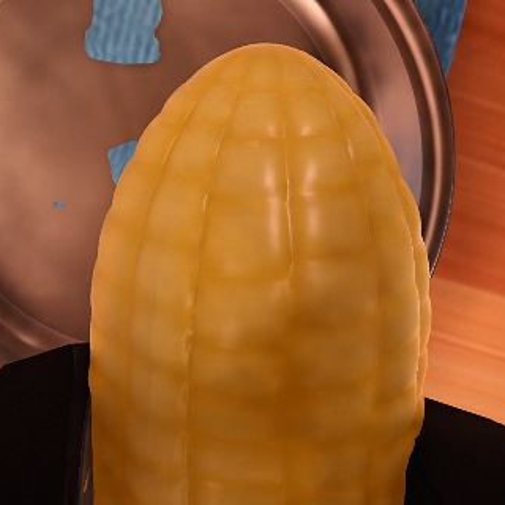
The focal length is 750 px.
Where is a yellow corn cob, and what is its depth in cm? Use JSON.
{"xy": [310, 321], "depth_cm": 5.6}
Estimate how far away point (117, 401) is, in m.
0.066
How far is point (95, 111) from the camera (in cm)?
14.0
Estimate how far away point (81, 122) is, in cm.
14.0
